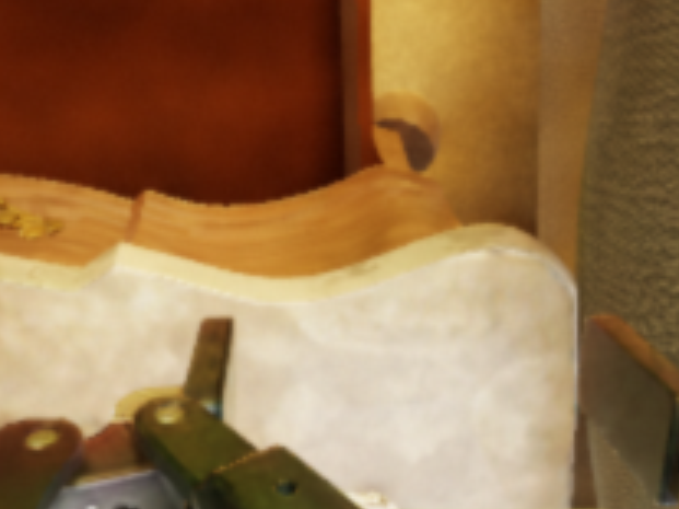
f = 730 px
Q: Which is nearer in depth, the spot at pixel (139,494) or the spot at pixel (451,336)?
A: The spot at pixel (139,494) is closer.
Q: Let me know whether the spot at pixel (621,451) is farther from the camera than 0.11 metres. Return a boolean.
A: true
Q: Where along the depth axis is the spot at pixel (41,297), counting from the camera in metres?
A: Approximately 0.259 metres.
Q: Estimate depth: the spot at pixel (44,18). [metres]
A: Depth: 0.432 metres.
